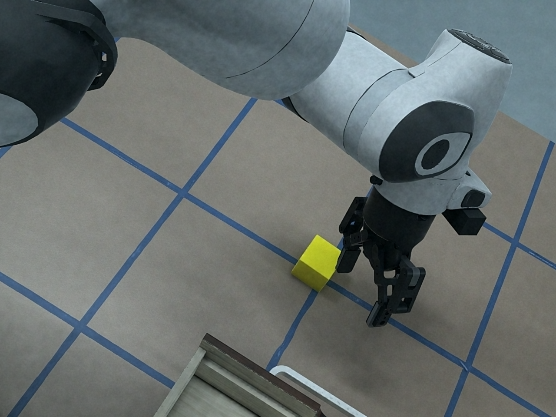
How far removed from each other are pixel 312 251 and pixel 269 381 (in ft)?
0.90

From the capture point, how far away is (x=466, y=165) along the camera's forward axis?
702 millimetres

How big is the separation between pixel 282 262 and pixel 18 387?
38.3 cm

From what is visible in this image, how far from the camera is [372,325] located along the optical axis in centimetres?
79.7

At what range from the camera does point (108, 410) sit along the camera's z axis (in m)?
0.84

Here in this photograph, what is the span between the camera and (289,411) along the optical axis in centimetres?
73.4

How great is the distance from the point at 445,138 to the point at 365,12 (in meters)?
2.00

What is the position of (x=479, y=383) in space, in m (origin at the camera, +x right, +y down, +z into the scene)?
(0.285, 0.247, 0.971)

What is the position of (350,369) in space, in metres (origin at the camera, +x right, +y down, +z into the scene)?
(0.098, 0.218, 0.936)

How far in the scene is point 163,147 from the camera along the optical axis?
3.379ft

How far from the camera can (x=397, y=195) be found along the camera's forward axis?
0.71 m

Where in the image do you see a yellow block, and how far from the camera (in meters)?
[321, 265], 0.942 meters

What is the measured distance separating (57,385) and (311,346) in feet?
1.08

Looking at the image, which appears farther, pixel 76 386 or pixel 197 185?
pixel 197 185

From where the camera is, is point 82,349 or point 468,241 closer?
point 82,349

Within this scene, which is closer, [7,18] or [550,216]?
[7,18]

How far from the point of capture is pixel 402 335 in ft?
3.21

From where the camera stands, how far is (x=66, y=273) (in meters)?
0.91
